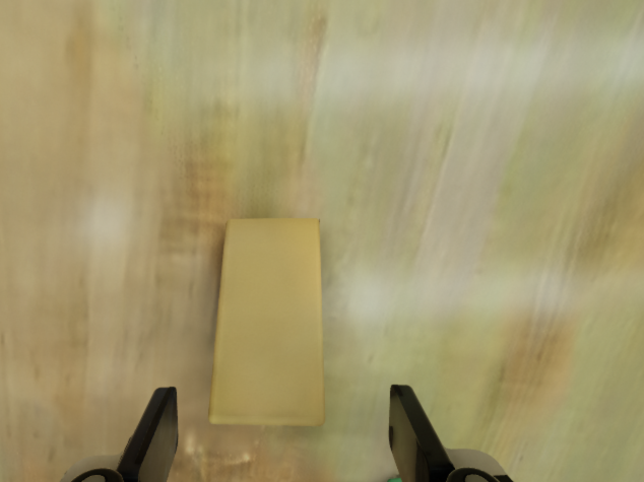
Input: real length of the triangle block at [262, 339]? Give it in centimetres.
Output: End to end, the triangle block at [262, 339] spans about 7.2 centimetres.
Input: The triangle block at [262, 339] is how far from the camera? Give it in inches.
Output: From where the picture was taken, the triangle block at [262, 339] is about 5.5 inches away.
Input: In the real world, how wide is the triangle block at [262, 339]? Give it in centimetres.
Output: The real-world width of the triangle block at [262, 339] is close to 3.7 centimetres.
